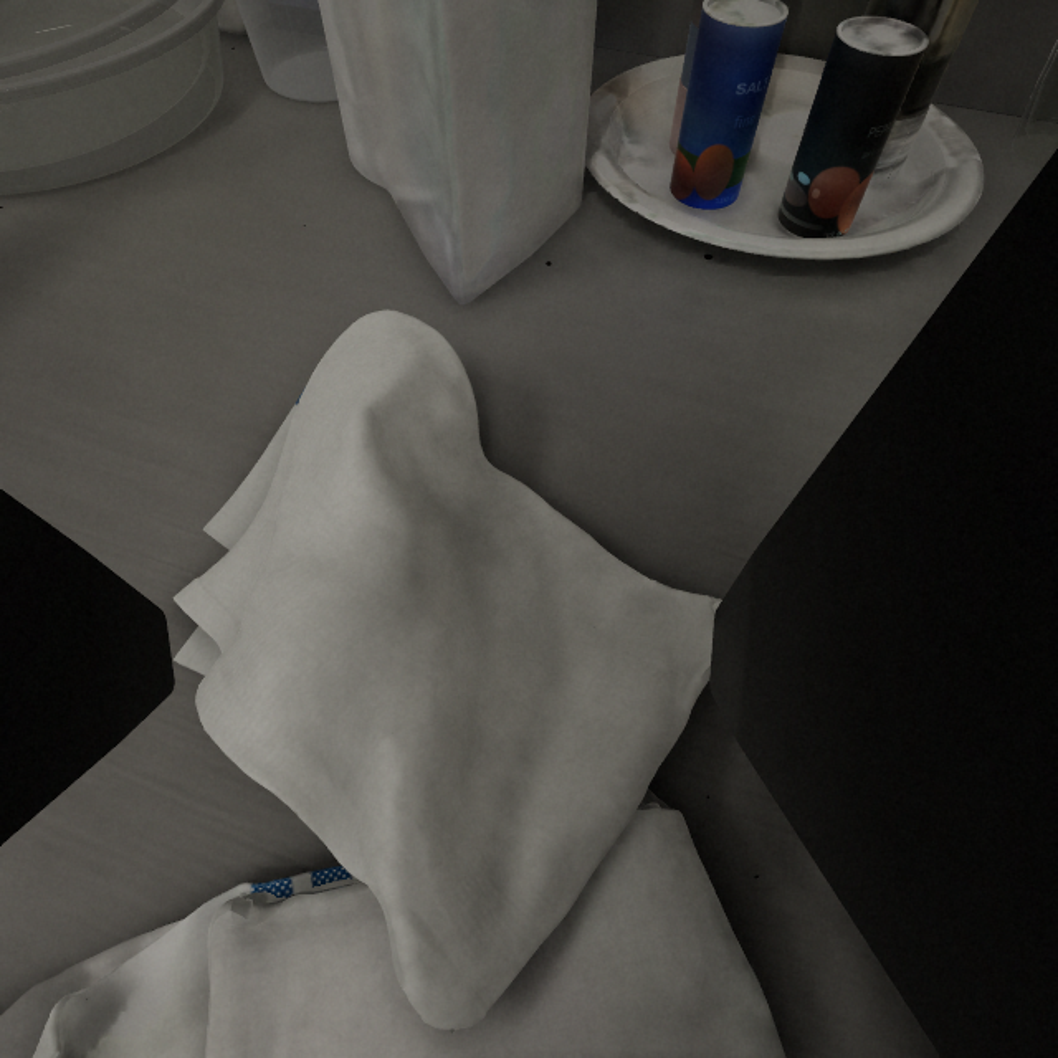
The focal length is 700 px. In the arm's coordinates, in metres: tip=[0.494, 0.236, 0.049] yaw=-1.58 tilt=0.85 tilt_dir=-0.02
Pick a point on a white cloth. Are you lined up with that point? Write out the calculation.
White cloth: pixel (450, 711)
Where the gripper would land if lowered vertically: (476, 808)
Offset right in the picture ≈ -0.007 m
Offset up in the picture ≈ 0.022 m
Picture right, in the arm's axes = (cos(yaw), sin(yaw)) = (cos(-1.58), sin(-1.58)) = (-0.009, -1.000)
Picture up, in the arm's axes = (-sin(yaw), cos(yaw)) = (1.000, -0.009)
Move = offset right * picture right + offset up * picture up = -0.007 * (-0.009, -1.000) + 0.022 * (1.000, -0.009) = (0.022, 0.007) m
Goal = tip + move = (0.494, 0.236) + (0.022, 0.007) = (0.516, 0.243) m
Length of the move = sqrt(0.022^2 + 0.007^2) = 0.023 m
Lined up (within 0.02 m)? 0.023 >= 0.02, so no
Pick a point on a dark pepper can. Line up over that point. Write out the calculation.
Dark pepper can: pixel (875, 66)
Where the gripper would land if lowered vertically: (476, 808)
Offset right in the picture ≈ 0.164 m
Offset up in the picture ≈ 0.300 m
Picture right, in the arm's axes = (cos(yaw), sin(yaw)) = (cos(-1.58), sin(-1.58)) = (-0.009, -1.000)
Picture up, in the arm's axes = (-sin(yaw), cos(yaw)) = (1.000, -0.009)
Move = offset right * picture right + offset up * picture up = 0.164 * (-0.009, -1.000) + 0.300 * (1.000, -0.009) = (0.299, -0.167) m
Goal = tip + move = (0.494, 0.236) + (0.299, -0.167) = (0.793, 0.069) m
Length of the move = sqrt(0.299^2 + (-0.167)^2) = 0.342 m
Already lined up (within 0.02 m)? 0.342 >= 0.02, so no
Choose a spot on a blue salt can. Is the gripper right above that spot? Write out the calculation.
Blue salt can: pixel (738, 78)
Where the gripper would land if lowered vertically: (476, 808)
Offset right in the picture ≈ 0.113 m
Offset up in the picture ≈ 0.326 m
Picture right, in the arm's axes = (cos(yaw), sin(yaw)) = (cos(-1.58), sin(-1.58)) = (-0.009, -1.000)
Picture up, in the arm's axes = (-sin(yaw), cos(yaw)) = (1.000, -0.009)
Move = offset right * picture right + offset up * picture up = 0.113 * (-0.009, -1.000) + 0.326 * (1.000, -0.009) = (0.325, -0.116) m
Goal = tip + move = (0.494, 0.236) + (0.325, -0.116) = (0.819, 0.120) m
Length of the move = sqrt(0.325^2 + (-0.116)^2) = 0.345 m
Lined up (within 0.02 m)? 0.345 >= 0.02, so no
